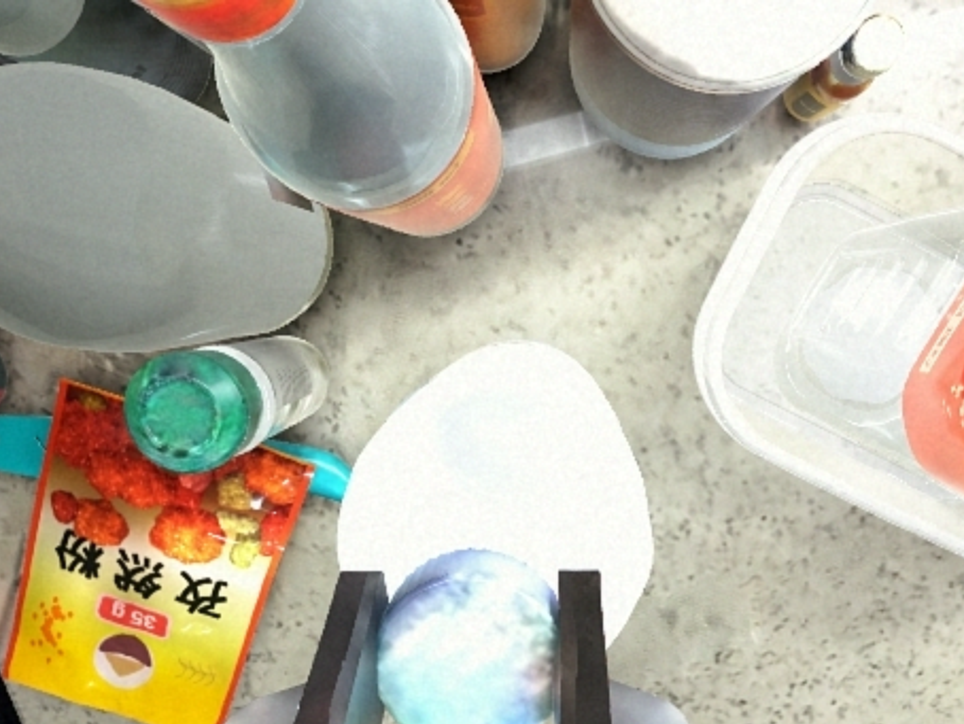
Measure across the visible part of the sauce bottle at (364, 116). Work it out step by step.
Physical size ≈ 6.5 cm
Edge pixels: (255, 156), (479, 76)
Size in the image = √((479 - 255)² + (156 - 76)²) = 238 px
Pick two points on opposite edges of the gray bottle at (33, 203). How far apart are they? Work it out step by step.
Physical size ≈ 7.1 cm
Edge pixels: (33, 62), (33, 339)
Size in the image = 339 - 62 = 277 px
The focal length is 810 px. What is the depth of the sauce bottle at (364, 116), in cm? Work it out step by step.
Depth = focal length · physical size / size in the image = 810 · 6.5 / 238 = 22.1 cm
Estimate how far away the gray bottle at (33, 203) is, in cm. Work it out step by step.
Depth = focal length · physical size / size in the image = 810 · 7.1 / 277 = 20.8 cm
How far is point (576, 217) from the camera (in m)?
0.364
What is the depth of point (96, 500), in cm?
37.3
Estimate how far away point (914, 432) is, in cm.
22.5
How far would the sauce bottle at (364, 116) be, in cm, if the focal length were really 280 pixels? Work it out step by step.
Depth = focal length · physical size / size in the image = 280 · 6.5 / 238 = 7.6 cm
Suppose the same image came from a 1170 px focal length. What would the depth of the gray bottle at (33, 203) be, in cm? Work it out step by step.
Depth = focal length · physical size / size in the image = 1170 · 7.1 / 277 = 30.0 cm
